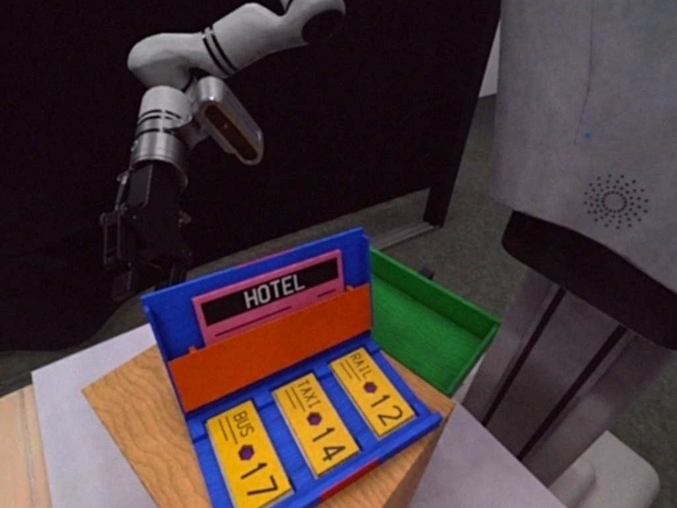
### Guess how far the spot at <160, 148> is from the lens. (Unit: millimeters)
398 mm

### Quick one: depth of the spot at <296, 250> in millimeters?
303 mm

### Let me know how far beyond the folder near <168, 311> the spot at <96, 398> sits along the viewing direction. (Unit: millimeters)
55 mm

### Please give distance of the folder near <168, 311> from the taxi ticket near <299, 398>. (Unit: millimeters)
129 mm

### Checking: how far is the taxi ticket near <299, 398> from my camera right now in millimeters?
323 mm

